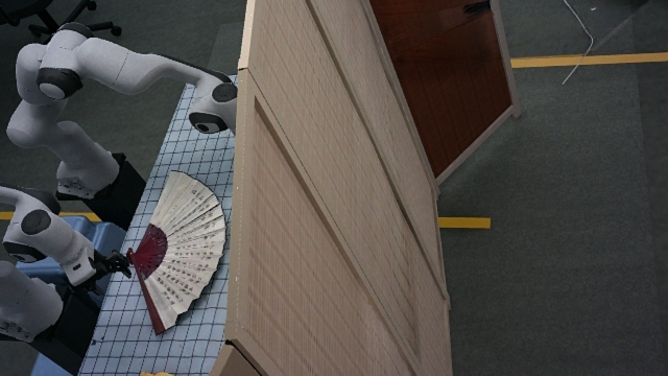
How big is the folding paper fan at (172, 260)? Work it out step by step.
Actual size ≈ 40.2 cm
Edges: (147, 306), (211, 190)
Size in pixels = √((211 − 147)² + (306 − 190)²) = 132 px
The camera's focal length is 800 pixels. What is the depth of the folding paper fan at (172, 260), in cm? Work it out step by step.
Distance = focal length × actual size ÷ size in pixels = 800 × 40.2 ÷ 132 = 243.6 cm
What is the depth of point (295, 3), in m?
1.609
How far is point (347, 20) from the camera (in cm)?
207.4
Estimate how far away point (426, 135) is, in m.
2.865
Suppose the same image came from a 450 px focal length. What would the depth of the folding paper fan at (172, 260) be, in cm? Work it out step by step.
Distance = focal length × actual size ÷ size in pixels = 450 × 40.2 ÷ 132 = 137.0 cm
